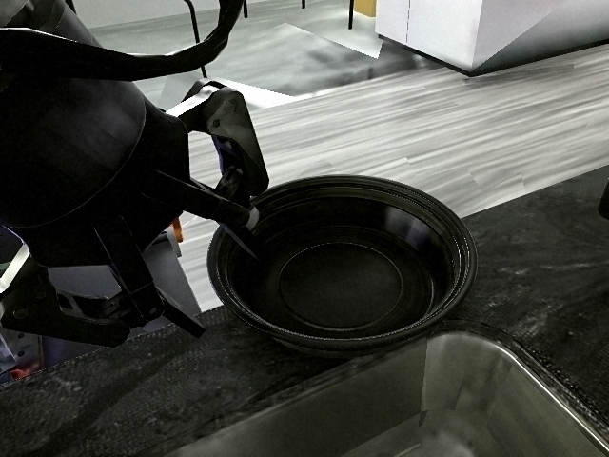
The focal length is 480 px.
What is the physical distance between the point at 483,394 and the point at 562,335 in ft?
0.247

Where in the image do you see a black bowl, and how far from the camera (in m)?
(367,246), 0.390 m

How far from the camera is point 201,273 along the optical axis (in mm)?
1655

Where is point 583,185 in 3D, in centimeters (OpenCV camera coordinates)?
(26.3, -4.1, 44.8)

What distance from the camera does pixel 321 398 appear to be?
0.306 meters

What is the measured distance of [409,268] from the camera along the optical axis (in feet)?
1.199

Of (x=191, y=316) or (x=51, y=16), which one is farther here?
(x=191, y=316)

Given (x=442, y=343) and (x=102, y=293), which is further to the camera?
(x=102, y=293)

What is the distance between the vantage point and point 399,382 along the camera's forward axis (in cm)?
33.9

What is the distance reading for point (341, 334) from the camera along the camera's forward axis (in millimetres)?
318

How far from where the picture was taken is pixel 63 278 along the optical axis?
557 millimetres

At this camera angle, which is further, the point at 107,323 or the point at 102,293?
the point at 102,293

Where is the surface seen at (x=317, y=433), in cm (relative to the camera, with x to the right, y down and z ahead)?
(0.9, 14.1, 32.6)

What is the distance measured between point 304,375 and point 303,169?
1.927 metres

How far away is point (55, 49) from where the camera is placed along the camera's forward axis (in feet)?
0.382

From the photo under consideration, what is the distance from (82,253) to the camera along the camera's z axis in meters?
0.201

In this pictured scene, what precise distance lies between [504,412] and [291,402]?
15.6 centimetres

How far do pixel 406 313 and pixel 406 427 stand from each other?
114 mm
